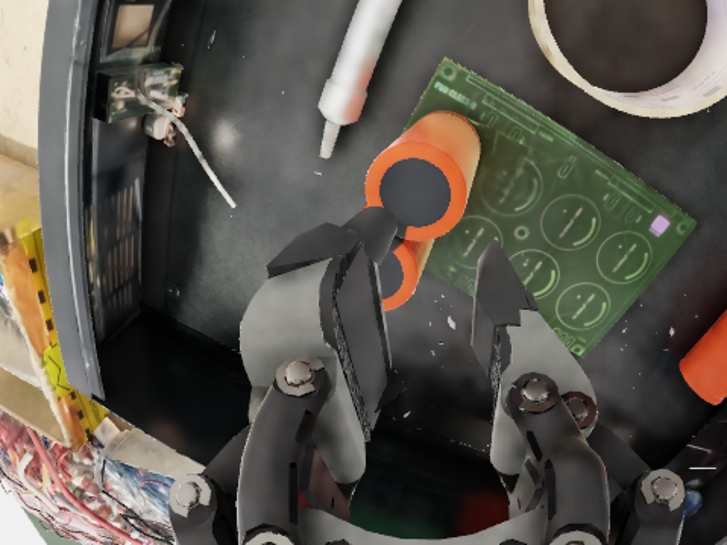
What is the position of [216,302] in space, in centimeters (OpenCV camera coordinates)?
(-10.1, 2.1, 30.7)

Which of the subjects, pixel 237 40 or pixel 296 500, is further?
pixel 237 40

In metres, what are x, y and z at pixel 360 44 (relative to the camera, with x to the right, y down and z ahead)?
(-0.004, -0.099, 0.186)

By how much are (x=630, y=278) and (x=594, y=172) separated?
0.062m

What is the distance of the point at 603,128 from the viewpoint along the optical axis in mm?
186

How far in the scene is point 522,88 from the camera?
0.190 m

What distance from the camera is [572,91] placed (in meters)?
0.183

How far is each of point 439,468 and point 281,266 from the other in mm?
259

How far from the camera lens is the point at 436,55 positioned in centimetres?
19.5

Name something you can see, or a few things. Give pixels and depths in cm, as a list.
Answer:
- tangled cables (91, 500): 42.4 cm

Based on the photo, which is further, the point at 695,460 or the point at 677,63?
the point at 695,460

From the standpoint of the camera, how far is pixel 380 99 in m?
0.213

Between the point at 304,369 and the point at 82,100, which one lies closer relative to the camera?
the point at 304,369

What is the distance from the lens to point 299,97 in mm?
224

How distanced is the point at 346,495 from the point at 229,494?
0.033 m

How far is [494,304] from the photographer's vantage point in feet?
0.346

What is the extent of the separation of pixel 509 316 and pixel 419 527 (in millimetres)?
216

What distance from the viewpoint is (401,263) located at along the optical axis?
0.548ft
